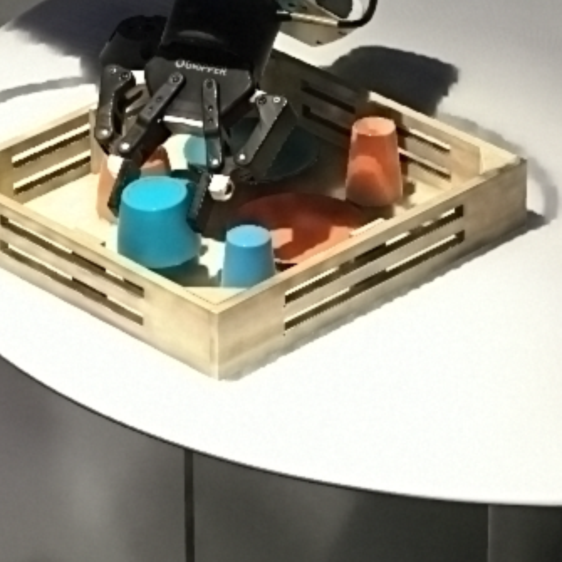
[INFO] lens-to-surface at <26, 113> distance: 9.6 ft
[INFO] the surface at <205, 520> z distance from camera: 13.0 ft
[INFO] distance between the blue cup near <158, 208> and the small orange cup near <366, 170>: 0.6 ft
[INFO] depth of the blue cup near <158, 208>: 8.7 ft
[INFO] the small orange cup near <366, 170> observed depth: 9.1 ft
